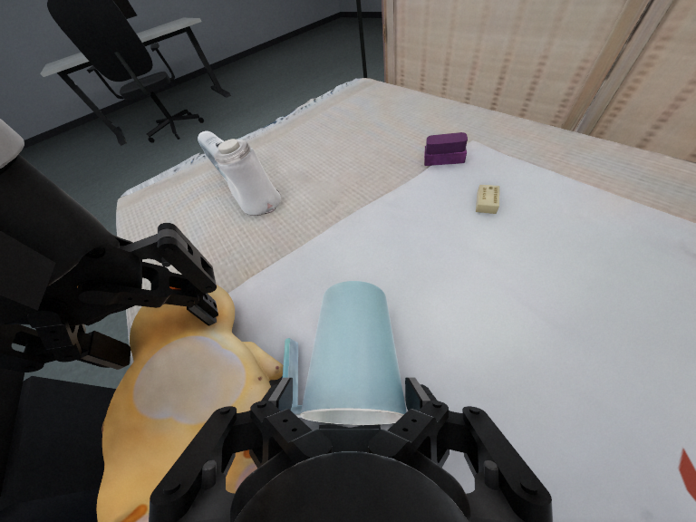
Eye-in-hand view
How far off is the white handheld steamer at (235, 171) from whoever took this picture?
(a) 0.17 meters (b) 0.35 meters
b
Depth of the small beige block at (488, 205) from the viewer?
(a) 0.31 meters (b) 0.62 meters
a
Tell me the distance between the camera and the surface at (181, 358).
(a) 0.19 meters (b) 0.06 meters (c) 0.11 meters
a
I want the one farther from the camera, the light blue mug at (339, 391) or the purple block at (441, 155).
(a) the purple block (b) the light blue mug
a
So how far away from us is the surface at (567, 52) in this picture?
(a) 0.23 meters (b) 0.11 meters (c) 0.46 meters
c
